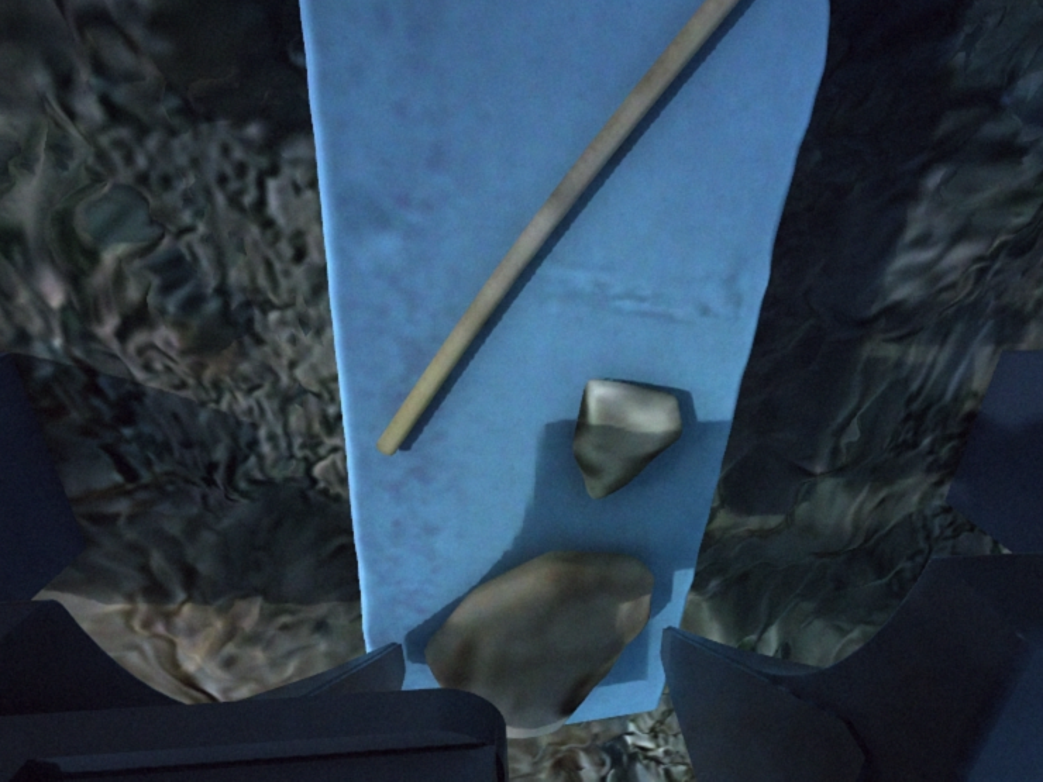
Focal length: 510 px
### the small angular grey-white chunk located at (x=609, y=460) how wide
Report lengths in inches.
0.9 inches.

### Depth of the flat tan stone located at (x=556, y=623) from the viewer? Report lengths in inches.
5.4 inches.

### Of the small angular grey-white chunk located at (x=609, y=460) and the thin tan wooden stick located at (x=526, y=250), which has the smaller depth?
The thin tan wooden stick.

